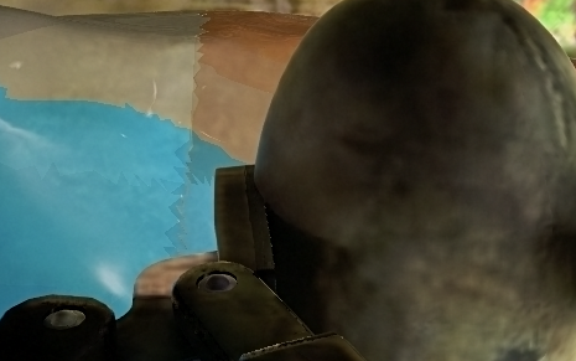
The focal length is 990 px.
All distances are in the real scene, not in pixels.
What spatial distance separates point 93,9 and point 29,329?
0.195 meters

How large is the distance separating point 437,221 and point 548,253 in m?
0.017

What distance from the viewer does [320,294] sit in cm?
14.5

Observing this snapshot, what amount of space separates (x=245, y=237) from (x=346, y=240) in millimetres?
14

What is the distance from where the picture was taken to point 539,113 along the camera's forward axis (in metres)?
0.135

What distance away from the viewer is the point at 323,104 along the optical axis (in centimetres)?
13.9

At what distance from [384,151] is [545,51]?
0.027 m

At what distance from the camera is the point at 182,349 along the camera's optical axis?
0.393 ft

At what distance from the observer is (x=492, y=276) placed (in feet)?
0.449

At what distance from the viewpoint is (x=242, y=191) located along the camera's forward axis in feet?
0.503

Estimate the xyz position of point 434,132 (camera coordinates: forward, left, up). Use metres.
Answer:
(0.133, -0.020, 0.006)

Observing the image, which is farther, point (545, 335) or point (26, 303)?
point (545, 335)

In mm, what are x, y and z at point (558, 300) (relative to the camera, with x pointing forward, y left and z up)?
(142, -39, -17)

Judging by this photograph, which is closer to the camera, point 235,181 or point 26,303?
point 26,303

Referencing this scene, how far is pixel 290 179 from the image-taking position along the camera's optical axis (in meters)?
0.144

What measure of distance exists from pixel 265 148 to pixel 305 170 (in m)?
0.011

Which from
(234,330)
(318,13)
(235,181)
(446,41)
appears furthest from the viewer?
(318,13)

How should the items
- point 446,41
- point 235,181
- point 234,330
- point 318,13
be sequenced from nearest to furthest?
1. point 234,330
2. point 446,41
3. point 235,181
4. point 318,13

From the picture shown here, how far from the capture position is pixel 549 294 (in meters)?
0.141

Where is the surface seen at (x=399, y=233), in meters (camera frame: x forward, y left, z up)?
(0.136, -0.015, -0.007)

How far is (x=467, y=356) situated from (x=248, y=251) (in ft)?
0.115

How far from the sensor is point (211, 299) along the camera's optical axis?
0.119 metres
